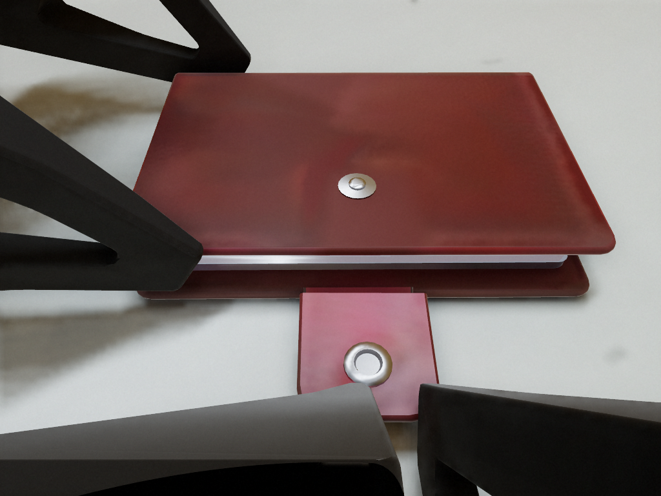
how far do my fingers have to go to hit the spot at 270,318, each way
Estimate: 2.4 centimetres left, 0.8 centimetres up and 3.4 centimetres forward.
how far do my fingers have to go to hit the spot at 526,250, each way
Estimate: 3.1 centimetres right, 2.5 centimetres up and 2.7 centimetres forward.
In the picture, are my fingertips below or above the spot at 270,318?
In the picture, the fingertips are below the spot at 270,318.
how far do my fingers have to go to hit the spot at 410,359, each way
Estimate: 0.4 centimetres right, 0.8 centimetres up and 0.8 centimetres forward.
